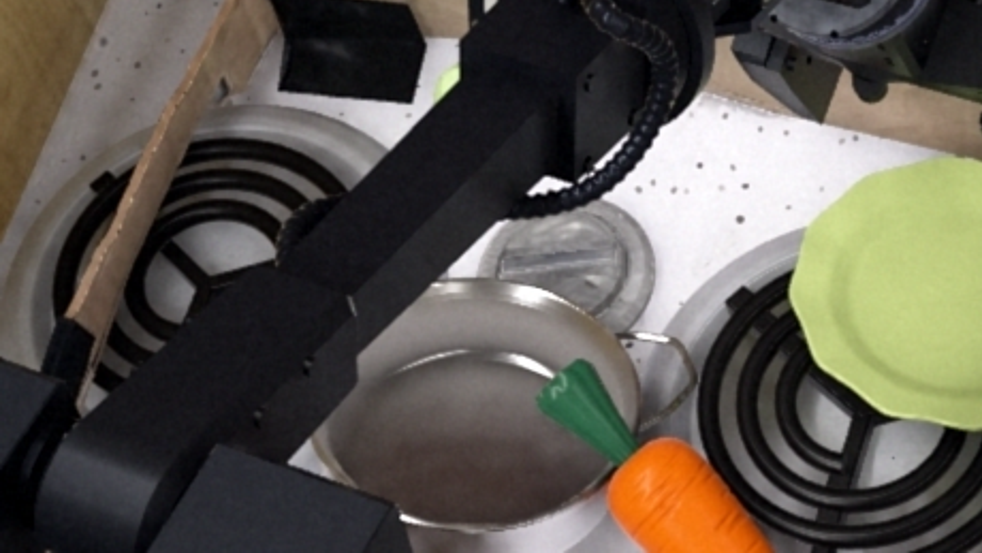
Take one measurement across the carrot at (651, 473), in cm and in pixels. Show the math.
True size: about 2.8 cm
Opposite edges: (608, 508), (688, 444)
Size in pixels = sqrt((688 - 608)^2 + (508 - 444)^2) = 102 px
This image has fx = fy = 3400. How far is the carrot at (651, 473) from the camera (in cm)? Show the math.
Depth = focal length * true size / size in pixels = 3400 * 2.8 / 102 = 93.3 cm
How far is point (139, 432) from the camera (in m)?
0.573
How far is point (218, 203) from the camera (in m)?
1.027
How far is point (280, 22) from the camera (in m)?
1.070
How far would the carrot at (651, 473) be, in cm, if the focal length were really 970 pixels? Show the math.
Depth = focal length * true size / size in pixels = 970 * 2.8 / 102 = 26.6 cm
